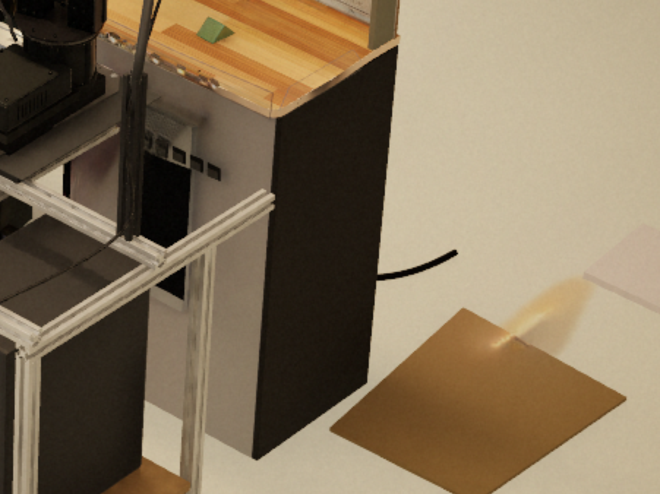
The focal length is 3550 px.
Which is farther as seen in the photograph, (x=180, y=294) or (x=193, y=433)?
(x=180, y=294)

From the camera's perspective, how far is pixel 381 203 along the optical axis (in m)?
4.566

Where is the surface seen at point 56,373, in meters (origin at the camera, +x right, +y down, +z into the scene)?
(-0.311, 0.144, 4.030)

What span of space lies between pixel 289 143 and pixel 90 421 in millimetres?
444

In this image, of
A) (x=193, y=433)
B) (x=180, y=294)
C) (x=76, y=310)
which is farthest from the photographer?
(x=180, y=294)

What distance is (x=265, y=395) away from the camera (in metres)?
4.525

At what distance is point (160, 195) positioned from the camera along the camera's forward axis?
14.638 ft

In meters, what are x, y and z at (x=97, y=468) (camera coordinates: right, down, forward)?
(-0.274, 0.261, 4.186)

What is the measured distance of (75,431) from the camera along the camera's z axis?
4.114 metres

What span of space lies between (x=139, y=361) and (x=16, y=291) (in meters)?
0.205

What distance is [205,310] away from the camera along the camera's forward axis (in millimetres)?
4130

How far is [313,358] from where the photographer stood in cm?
458.8

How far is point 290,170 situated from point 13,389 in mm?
546

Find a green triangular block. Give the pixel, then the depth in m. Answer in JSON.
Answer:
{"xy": [215, 29], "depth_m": 4.388}

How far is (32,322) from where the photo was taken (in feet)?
13.081

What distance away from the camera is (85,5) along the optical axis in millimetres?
4128

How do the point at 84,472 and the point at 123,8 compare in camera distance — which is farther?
the point at 123,8

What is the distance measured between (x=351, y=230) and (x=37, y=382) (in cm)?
74.8
